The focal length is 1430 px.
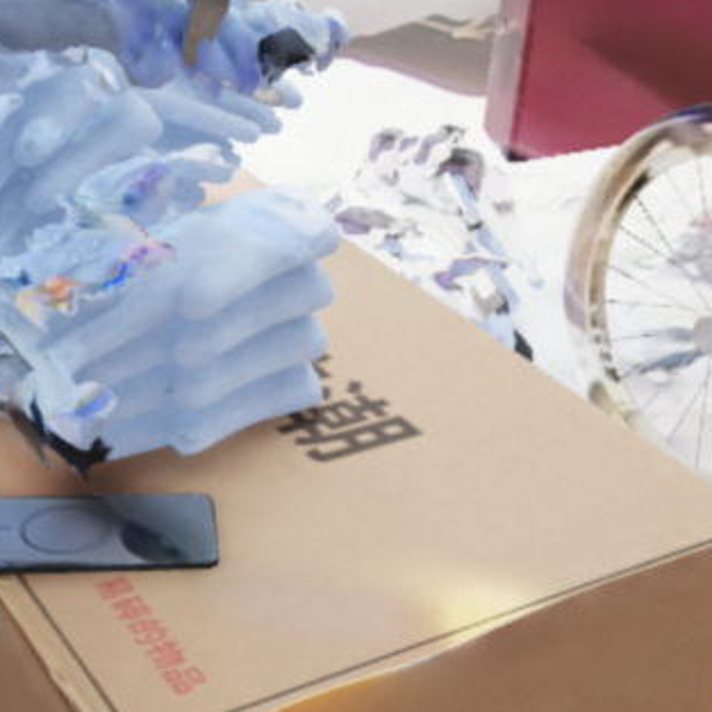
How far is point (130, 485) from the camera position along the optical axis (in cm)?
92.5

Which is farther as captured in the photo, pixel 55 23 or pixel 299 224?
pixel 299 224

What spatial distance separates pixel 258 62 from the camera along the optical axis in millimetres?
845

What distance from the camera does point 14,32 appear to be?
787 millimetres

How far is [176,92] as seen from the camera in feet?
3.785

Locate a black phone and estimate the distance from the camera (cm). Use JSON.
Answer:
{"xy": [110, 535], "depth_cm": 86.3}

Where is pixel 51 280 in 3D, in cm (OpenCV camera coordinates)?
(-18.4, -4.6, 85.6)

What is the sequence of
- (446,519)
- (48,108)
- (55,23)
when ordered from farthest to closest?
(48,108) > (446,519) > (55,23)

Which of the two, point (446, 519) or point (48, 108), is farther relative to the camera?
point (48, 108)

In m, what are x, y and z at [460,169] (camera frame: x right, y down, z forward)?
(0.143, -0.259, 2.056)

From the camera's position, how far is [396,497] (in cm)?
93.5

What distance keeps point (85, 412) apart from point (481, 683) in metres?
0.284

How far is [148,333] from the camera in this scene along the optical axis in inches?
36.04

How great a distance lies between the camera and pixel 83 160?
103.8 cm

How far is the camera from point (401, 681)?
2.603 feet

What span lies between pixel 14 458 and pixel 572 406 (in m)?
0.401

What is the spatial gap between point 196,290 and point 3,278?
0.122 meters

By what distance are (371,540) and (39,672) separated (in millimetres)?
228
